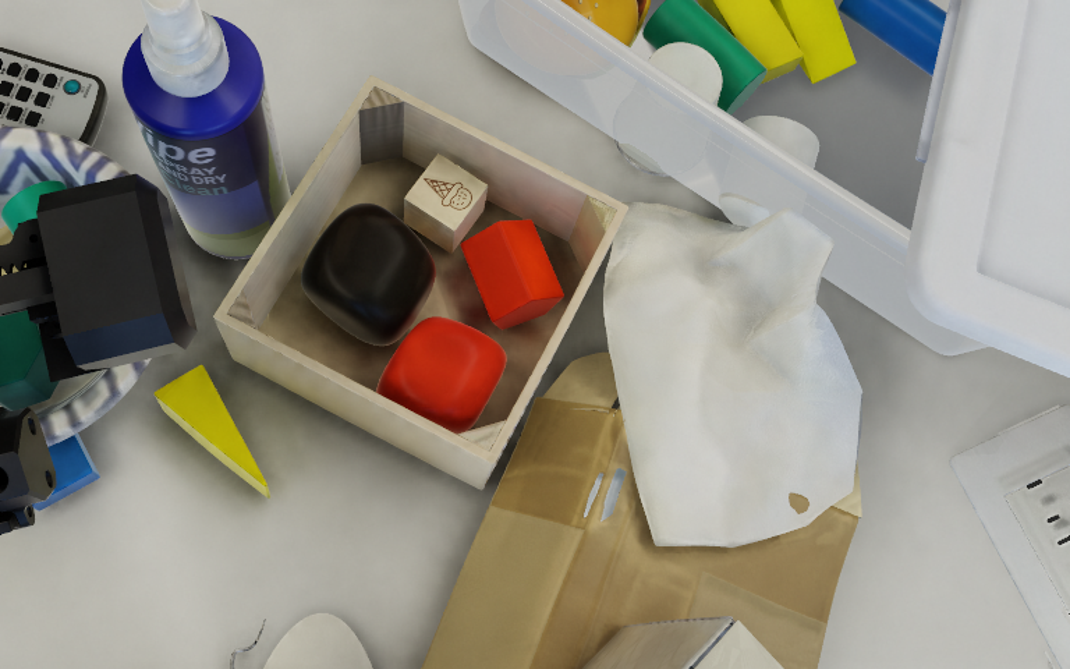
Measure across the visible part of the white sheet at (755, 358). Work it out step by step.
Real size ~ 9.5 cm
Opposite edges: (615, 385), (841, 343)
Size in the image = sqrt((841 - 615)**2 + (385 - 343)**2) = 230 px
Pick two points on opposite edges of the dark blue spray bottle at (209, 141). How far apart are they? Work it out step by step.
Real size ~ 4.9 cm
Opposite edges: (151, 156), (274, 125)
Size in the image = sqrt((274 - 151)**2 + (156 - 125)**2) = 127 px
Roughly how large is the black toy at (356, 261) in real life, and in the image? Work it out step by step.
Real size ~ 5.5 cm
Opposite edges: (321, 234), (419, 312)
Size in the image = sqrt((419 - 321)**2 + (312 - 234)**2) = 125 px
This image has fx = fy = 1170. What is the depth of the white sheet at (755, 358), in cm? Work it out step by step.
Distance from the camera = focal length * real size / size in the image = 1170 * 9.5 / 230 = 48.3 cm
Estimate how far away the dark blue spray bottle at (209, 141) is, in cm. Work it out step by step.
Distance from the camera = focal length * real size / size in the image = 1170 * 4.9 / 127 = 45.1 cm
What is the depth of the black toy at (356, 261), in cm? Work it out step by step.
Distance from the camera = focal length * real size / size in the image = 1170 * 5.5 / 125 = 51.5 cm
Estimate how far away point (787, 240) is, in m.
0.49
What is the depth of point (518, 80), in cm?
59.9
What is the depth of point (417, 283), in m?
0.51
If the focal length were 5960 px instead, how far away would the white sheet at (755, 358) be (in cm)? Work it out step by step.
Distance from the camera = focal length * real size / size in the image = 5960 * 9.5 / 230 = 246.2 cm
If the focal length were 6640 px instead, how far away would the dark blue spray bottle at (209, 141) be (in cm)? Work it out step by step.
Distance from the camera = focal length * real size / size in the image = 6640 * 4.9 / 127 = 256.2 cm
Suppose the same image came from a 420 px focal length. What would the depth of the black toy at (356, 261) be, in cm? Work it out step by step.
Distance from the camera = focal length * real size / size in the image = 420 * 5.5 / 125 = 18.5 cm
